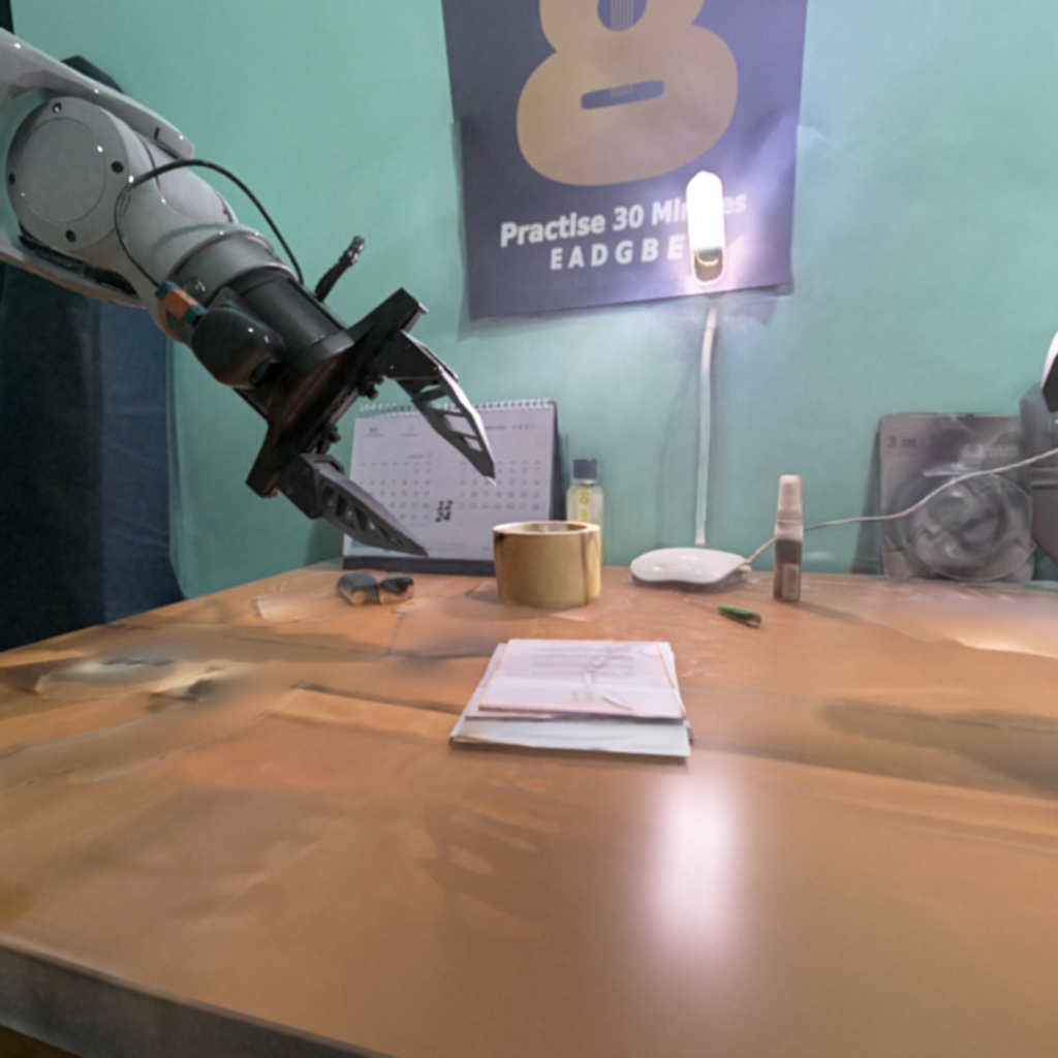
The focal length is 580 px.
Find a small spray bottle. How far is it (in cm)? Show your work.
Pixel: (792, 551)
Opposite edges: (786, 602), (789, 520)
Span in pixels = √((789 - 786)² + (602 - 520)²) = 82 px
Physical span ≈ 7.0 cm
Distance from the camera = focal length × physical span / span in pixels = 580 × 7.0 / 82 = 49.5 cm
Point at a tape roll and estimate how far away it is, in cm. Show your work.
Pixel: (531, 574)
Opposite edges: (495, 565), (600, 565)
Span in pixels = 600 - 495 = 105 px
Physical span ≈ 9.3 cm
Distance from the camera = focal length × physical span / span in pixels = 580 × 9.3 / 105 = 51.4 cm
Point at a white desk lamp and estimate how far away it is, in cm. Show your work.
Pixel: (692, 567)
Opposite edges: (630, 569), (751, 569)
Span in pixels = 751 - 630 = 121 px
Physical span ≈ 11.6 cm
Distance from the camera = focal length × physical span / span in pixels = 580 × 11.6 / 121 = 55.6 cm
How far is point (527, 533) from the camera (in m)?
0.49
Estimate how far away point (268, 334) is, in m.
0.28
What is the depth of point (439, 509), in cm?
64.9
